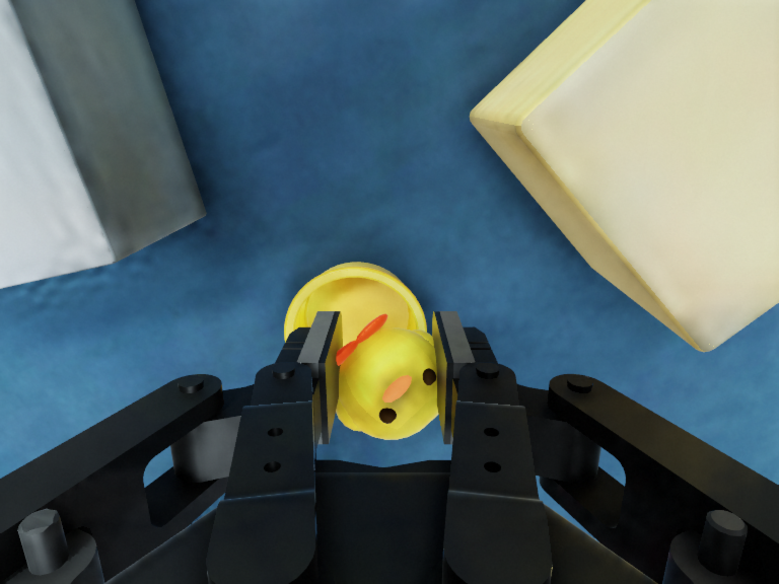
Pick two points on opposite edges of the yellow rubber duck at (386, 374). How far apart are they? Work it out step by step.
Physical size: about 3.5 cm
Edge pixels: (386, 314), (386, 439)
Size in the image = 439 - 314 = 125 px
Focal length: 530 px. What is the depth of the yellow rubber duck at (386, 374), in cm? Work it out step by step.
Distance from the camera = focal length * physical size / size in the image = 530 * 3.5 / 125 = 14.8 cm
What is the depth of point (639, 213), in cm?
11.3
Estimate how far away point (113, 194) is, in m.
0.127
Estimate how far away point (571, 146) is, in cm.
10.8
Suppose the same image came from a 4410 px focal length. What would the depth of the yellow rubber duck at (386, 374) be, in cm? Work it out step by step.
Distance from the camera = focal length * physical size / size in the image = 4410 * 3.5 / 125 = 123.5 cm
